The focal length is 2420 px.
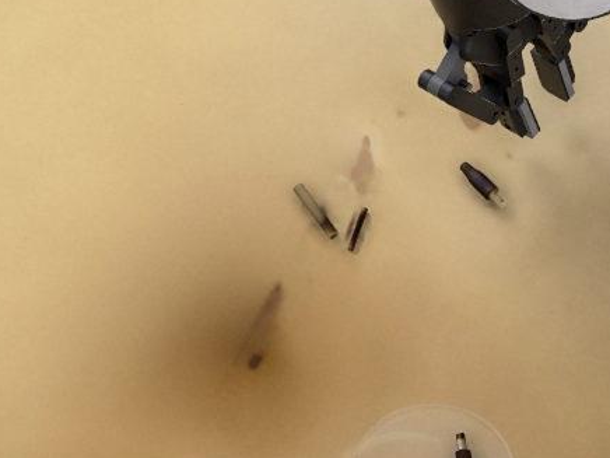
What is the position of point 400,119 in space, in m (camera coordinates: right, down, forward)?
(0.060, -0.068, 1.506)

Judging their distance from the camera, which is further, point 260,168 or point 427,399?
point 260,168

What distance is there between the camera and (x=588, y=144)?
4.879ft

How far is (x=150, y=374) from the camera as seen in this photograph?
1422 mm

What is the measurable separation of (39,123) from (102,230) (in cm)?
9.2

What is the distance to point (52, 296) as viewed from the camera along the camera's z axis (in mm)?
1455

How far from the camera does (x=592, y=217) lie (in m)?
1.459

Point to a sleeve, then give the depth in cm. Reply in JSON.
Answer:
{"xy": [304, 196], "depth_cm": 147.3}

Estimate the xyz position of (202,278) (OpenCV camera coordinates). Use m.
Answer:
(-0.062, 0.029, 1.455)

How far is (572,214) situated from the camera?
146.1cm

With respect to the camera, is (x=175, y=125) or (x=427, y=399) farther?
(x=175, y=125)

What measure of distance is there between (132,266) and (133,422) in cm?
10.6

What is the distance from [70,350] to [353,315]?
169mm

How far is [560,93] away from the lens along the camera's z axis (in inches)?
58.03

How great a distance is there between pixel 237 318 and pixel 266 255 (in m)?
0.046

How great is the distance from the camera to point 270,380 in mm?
1414

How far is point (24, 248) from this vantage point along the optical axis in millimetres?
1474
